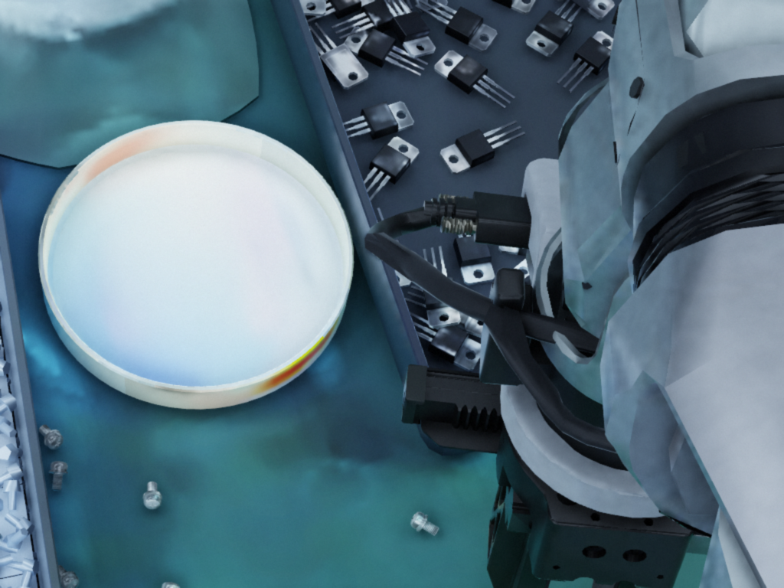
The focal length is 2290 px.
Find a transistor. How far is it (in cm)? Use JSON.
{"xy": [463, 23], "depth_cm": 77.4}
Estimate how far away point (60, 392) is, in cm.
70.0
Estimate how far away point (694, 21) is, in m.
0.442
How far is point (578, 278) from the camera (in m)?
0.493
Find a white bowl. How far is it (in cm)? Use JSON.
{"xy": [220, 305], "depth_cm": 71.8}
